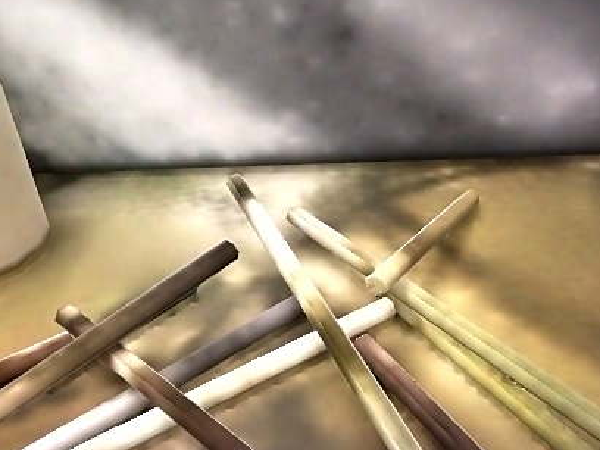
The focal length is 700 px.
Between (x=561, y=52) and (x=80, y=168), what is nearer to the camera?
(x=561, y=52)

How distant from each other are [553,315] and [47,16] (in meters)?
0.10

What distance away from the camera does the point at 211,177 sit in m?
0.15

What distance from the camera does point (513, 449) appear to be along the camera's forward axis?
8.4 centimetres

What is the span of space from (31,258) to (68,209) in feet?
0.06

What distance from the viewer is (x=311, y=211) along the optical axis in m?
0.14

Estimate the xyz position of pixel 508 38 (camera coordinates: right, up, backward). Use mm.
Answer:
(40, 36, -133)

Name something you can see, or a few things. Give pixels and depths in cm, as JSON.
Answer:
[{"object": "thin brown stick", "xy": [75, 358], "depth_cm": 9.3}]

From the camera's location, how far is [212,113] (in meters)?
0.14

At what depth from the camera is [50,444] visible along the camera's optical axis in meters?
0.09

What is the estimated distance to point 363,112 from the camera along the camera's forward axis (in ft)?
0.47

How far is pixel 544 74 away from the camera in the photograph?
0.14 meters

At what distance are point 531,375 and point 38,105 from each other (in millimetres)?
110

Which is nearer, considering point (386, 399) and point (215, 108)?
point (386, 399)

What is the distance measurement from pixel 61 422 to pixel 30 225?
0.04m

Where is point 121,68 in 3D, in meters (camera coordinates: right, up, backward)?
(-0.034, 0.030, -0.142)

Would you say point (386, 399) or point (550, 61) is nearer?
point (386, 399)

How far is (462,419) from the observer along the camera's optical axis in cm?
8.9
